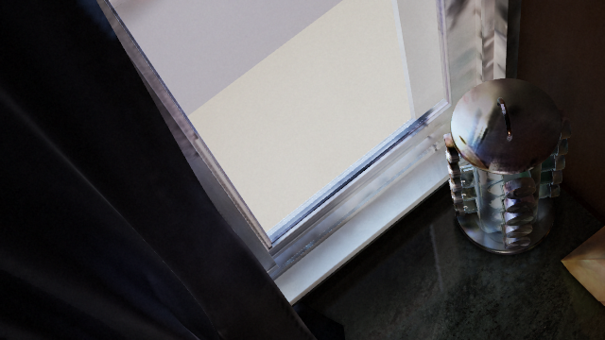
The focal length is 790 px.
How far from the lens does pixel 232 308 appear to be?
3.538 ft

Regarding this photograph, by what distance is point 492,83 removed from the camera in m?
1.233

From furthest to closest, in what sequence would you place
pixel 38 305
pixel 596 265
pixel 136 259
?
pixel 596 265 > pixel 136 259 > pixel 38 305

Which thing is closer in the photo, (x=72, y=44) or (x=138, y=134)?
(x=72, y=44)

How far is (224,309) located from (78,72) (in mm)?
504

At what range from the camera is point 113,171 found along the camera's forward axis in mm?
762

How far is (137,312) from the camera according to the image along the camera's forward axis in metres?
0.918

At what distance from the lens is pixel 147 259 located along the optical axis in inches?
38.19

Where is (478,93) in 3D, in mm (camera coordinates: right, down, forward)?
(274, -118, 1230)

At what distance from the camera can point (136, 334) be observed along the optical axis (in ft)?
3.330

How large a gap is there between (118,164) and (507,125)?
625mm

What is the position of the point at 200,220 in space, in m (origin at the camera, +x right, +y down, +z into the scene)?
(-0.119, 0.059, 0.930)

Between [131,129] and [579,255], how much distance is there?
902 millimetres

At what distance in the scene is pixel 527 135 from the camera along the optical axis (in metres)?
1.179

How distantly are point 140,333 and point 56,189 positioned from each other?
0.298 meters

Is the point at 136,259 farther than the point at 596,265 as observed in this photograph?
No

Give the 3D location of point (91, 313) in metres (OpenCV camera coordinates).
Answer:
(-0.248, 0.168, 0.930)

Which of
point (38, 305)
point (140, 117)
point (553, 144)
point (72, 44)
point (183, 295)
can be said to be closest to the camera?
point (72, 44)

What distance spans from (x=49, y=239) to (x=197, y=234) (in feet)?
0.649

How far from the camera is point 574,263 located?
4.440 ft

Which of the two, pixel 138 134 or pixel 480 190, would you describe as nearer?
pixel 138 134

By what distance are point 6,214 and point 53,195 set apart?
0.077m

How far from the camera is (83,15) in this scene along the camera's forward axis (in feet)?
2.038
